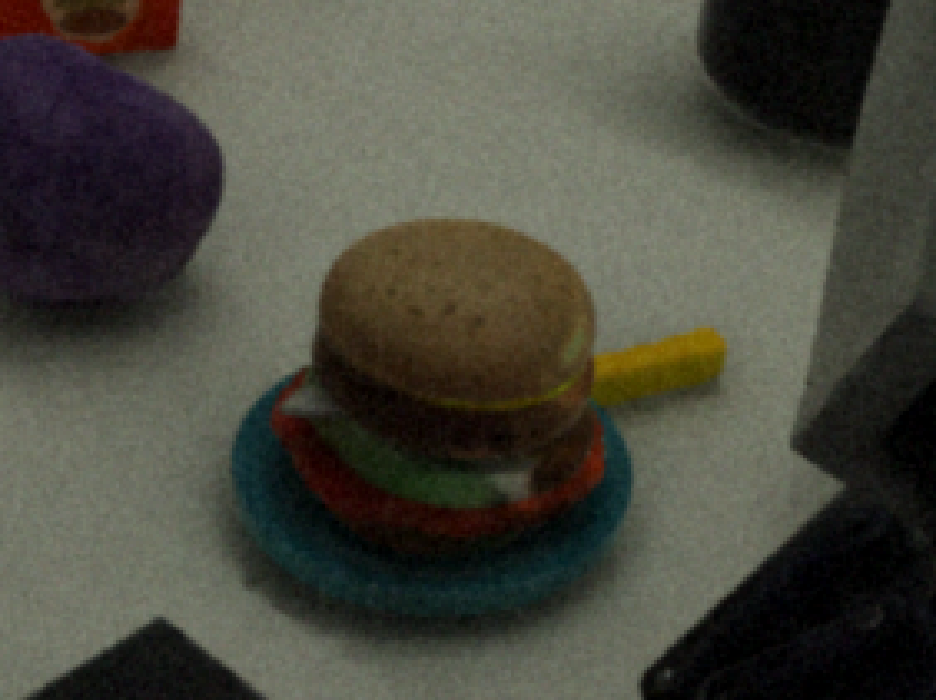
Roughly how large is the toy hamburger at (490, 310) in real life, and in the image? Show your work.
Actual size: about 6.3 cm
Edge pixels: (318, 310), (594, 310)
Apparent size = 594 - 318 = 276 px
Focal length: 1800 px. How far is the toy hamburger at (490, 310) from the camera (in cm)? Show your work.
Depth = focal length * actual size / apparent size = 1800 * 6.3 / 276 = 41.1 cm
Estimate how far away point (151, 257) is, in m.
0.482
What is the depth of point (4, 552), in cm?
42.1
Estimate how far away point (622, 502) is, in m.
0.437
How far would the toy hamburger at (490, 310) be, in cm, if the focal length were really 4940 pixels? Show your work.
Depth = focal length * actual size / apparent size = 4940 * 6.3 / 276 = 112.8 cm
